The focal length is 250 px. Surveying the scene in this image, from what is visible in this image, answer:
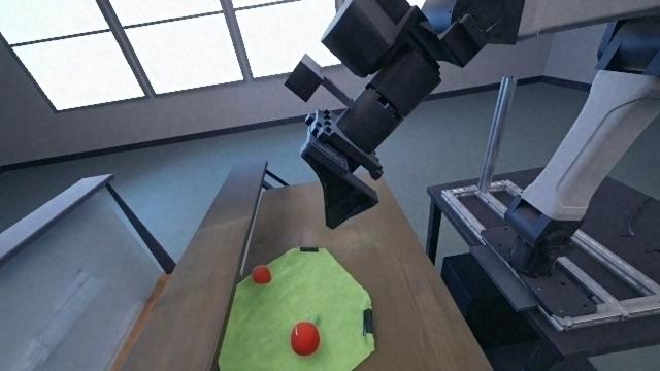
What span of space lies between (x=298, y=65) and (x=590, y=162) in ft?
1.283

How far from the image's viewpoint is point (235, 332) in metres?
0.473

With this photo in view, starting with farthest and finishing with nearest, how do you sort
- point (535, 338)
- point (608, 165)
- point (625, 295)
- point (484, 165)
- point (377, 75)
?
point (535, 338), point (484, 165), point (625, 295), point (608, 165), point (377, 75)

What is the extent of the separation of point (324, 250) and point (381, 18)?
512 mm

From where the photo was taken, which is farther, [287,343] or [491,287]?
[491,287]

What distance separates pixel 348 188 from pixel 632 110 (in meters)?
0.342

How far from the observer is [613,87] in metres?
0.297

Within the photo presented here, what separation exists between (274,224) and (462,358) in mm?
535

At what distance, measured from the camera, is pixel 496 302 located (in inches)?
28.25

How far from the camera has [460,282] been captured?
75.7 cm

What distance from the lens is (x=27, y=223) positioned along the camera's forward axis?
1.499 ft

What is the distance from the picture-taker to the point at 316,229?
0.692 m

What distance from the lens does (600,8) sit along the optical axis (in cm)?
22.6

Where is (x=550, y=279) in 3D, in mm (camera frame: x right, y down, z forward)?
(387, 166, 433)

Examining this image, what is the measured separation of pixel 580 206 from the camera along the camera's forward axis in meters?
0.356

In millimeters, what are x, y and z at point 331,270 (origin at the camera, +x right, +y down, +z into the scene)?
(4, 195, 564)

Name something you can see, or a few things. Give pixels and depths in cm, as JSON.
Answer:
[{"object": "red toy tomato", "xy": [302, 335], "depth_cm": 40.4}]

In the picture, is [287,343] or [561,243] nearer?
[561,243]
